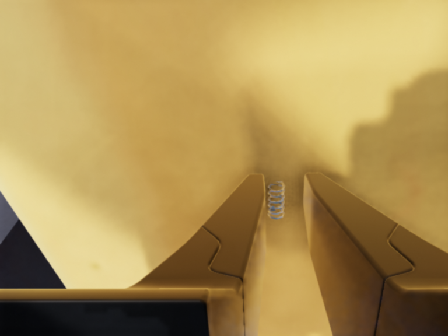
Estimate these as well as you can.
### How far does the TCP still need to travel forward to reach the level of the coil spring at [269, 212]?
0.005 metres

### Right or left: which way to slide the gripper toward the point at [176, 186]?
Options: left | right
left

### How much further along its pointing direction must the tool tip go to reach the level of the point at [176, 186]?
0.008 metres

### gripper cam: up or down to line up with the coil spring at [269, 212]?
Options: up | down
down

